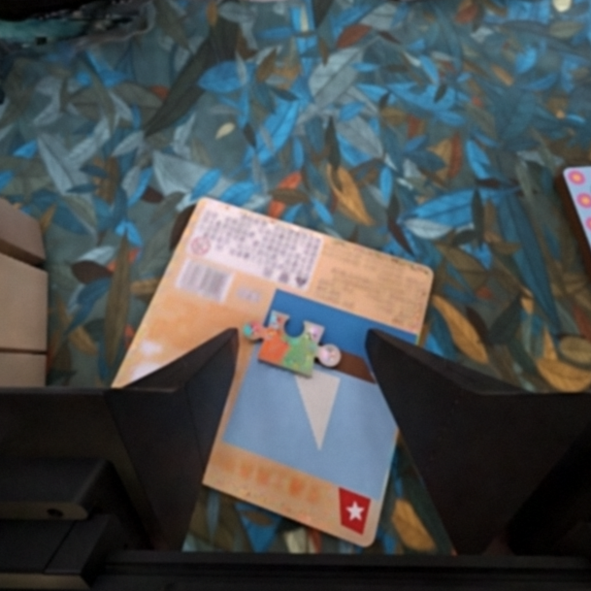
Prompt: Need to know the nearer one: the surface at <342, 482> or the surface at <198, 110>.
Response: the surface at <342, 482>

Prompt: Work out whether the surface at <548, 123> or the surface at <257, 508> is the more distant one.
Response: the surface at <548, 123>

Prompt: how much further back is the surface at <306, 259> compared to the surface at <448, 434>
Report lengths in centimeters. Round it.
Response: ~8 cm

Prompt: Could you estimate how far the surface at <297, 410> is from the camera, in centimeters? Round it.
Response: ~11 cm

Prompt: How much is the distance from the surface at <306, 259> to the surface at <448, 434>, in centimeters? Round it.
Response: ~10 cm

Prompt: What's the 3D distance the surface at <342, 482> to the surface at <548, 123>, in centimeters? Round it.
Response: ~27 cm

